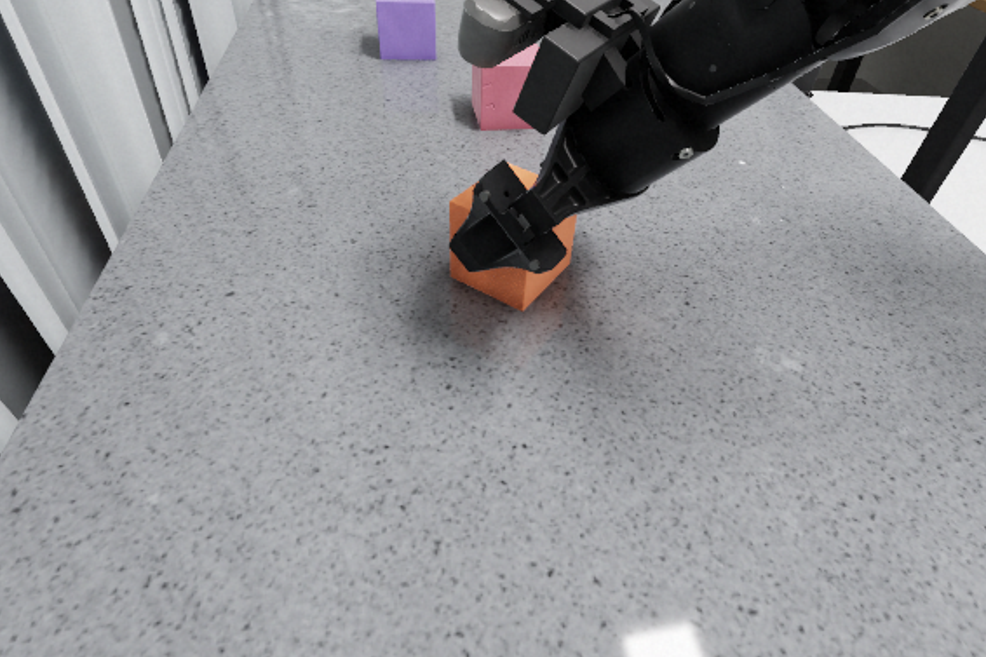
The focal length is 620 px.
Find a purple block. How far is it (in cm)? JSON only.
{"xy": [405, 27], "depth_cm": 66.4}
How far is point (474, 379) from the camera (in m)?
0.350
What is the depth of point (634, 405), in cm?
34.3
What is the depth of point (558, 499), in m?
0.297
